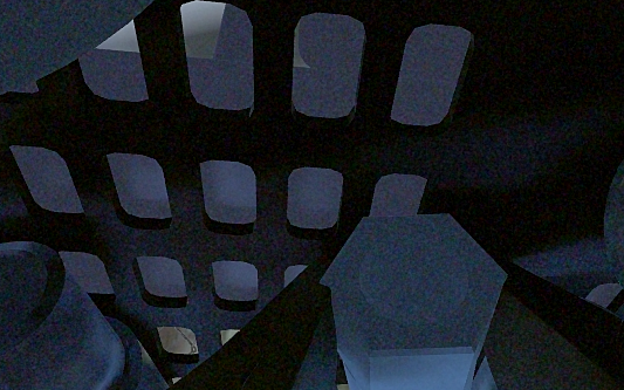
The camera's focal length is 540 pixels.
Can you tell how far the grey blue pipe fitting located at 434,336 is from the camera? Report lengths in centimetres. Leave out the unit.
8.2
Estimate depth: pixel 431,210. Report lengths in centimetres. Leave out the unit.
10.1
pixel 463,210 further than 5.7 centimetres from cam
yes
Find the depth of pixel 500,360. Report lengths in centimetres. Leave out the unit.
9.1
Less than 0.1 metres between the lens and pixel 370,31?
yes
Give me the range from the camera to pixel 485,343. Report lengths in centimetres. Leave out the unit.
9.8
